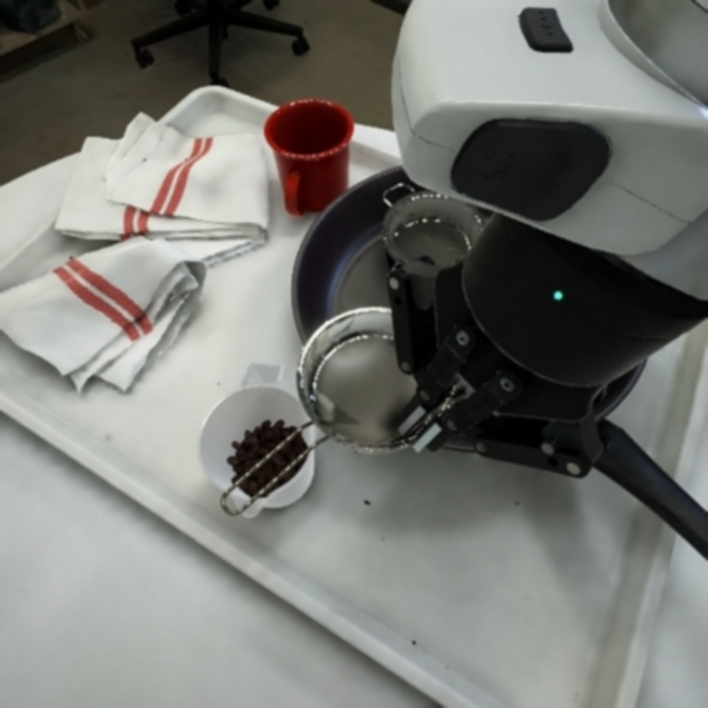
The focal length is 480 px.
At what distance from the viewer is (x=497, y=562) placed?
14.28 inches

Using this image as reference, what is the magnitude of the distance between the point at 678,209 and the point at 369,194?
41.1 centimetres

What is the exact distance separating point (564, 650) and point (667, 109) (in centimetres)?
36.3

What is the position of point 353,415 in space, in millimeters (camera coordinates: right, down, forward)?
(0, 40, 307)

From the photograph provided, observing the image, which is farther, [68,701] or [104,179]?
[104,179]

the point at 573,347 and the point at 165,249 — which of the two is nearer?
the point at 573,347

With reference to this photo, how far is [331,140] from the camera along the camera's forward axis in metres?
0.531

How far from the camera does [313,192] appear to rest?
50.5 cm

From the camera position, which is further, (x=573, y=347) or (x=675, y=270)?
(x=573, y=347)

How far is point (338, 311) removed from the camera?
0.467 meters

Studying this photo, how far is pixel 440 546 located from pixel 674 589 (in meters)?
0.176

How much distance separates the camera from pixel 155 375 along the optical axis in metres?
0.443

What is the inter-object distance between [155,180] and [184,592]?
1.362 feet

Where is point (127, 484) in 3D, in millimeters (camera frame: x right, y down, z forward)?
(-177, 102, 372)

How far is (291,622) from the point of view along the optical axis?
35.2cm

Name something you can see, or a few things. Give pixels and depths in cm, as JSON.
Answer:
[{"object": "red cup", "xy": [304, 137], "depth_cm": 53.3}, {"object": "red striped towel", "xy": [151, 168], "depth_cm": 53.7}]

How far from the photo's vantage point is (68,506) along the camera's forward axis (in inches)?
15.55

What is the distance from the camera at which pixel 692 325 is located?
142 millimetres
